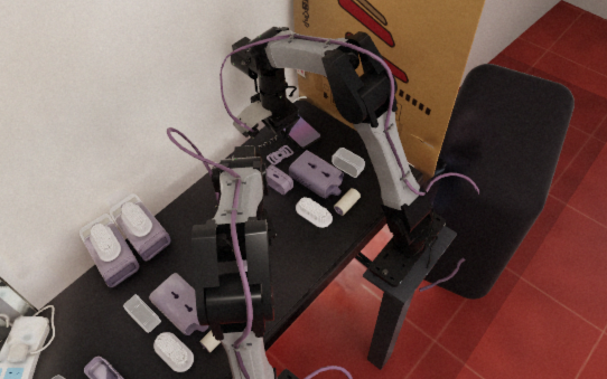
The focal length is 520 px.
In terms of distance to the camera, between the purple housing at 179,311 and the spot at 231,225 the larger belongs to the purple housing at 179,311.
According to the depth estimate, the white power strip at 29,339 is 98.2cm from the camera.
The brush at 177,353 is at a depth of 98.0cm.
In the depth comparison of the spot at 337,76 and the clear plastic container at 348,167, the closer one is the spot at 337,76.
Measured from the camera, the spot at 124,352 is 101.0cm away.
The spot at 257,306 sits 61.6cm from the camera.
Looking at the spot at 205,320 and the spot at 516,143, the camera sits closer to the spot at 205,320.
